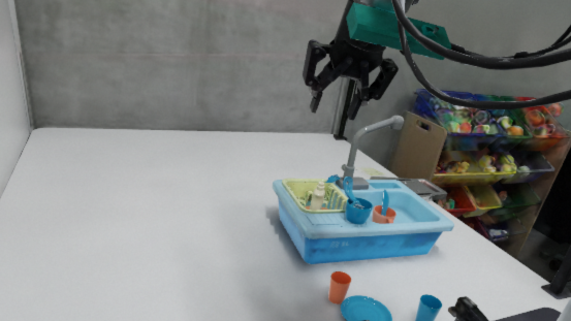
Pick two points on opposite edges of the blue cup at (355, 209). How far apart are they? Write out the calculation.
Real size ~ 5.3 cm
Opposite edges: (346, 208), (370, 213)
Apparent size = sqrt((370 - 346)**2 + (213 - 208)**2) = 25 px
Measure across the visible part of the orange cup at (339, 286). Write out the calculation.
Real size ~ 6.4 cm
Opposite edges: (337, 304), (341, 271)
Apparent size = sqrt((341 - 337)**2 + (304 - 271)**2) = 33 px
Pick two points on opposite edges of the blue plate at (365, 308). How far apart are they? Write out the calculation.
Real size ~ 9.9 cm
Opposite edges: (340, 306), (392, 319)
Apparent size = sqrt((392 - 340)**2 + (319 - 306)**2) = 54 px
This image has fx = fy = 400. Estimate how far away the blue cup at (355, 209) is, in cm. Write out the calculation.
Distance = focal length * real size / apparent size = 400 * 5.3 / 25 = 84.8 cm
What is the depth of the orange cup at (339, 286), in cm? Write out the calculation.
Distance = focal length * real size / apparent size = 400 * 6.4 / 33 = 77.6 cm
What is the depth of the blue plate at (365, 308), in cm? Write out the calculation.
Distance = focal length * real size / apparent size = 400 * 9.9 / 54 = 73.3 cm
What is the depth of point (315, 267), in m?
0.884
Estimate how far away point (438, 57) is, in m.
0.501
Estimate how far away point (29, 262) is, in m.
0.765
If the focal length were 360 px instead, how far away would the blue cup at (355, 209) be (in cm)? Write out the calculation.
Distance = focal length * real size / apparent size = 360 * 5.3 / 25 = 76.3 cm
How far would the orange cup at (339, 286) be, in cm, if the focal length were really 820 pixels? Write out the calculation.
Distance = focal length * real size / apparent size = 820 * 6.4 / 33 = 159.0 cm
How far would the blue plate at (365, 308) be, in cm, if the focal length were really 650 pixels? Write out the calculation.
Distance = focal length * real size / apparent size = 650 * 9.9 / 54 = 119.2 cm
